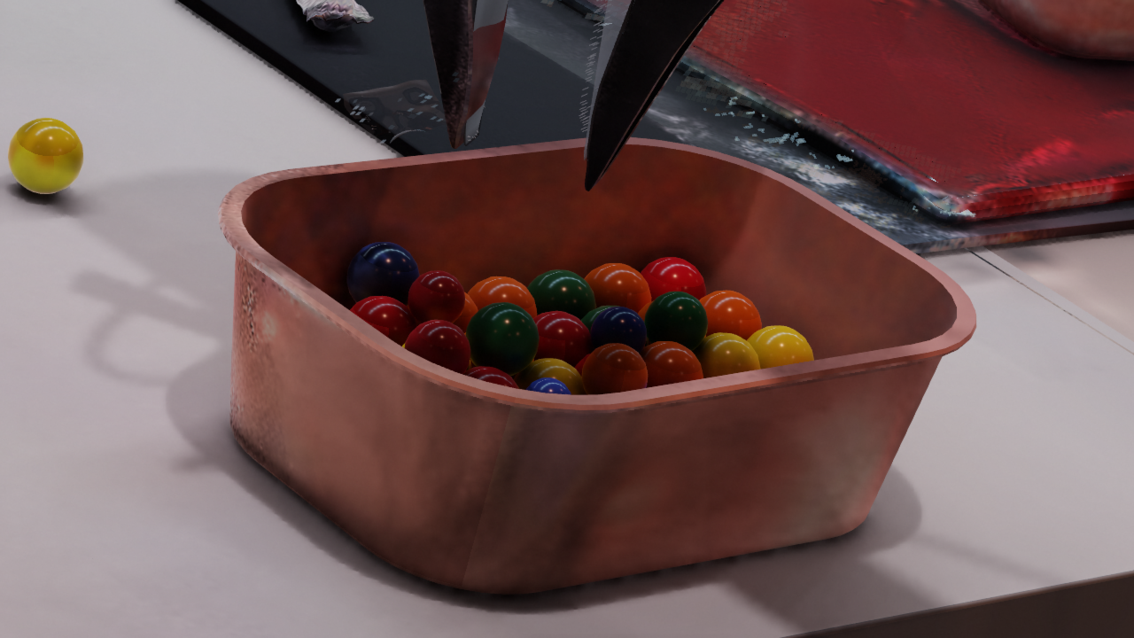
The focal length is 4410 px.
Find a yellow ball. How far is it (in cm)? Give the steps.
Location: (41, 150)
Endpoints: (46, 118), (46, 194)
Size in the image = 194 - 118 = 76 px
Real size ≈ 1.8 cm
Depth = focal length * real size / size in the image = 4410 * 1.8 / 76 = 104.4 cm
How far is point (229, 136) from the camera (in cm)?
114.2
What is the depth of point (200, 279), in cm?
105.4
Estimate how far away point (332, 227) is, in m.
1.00
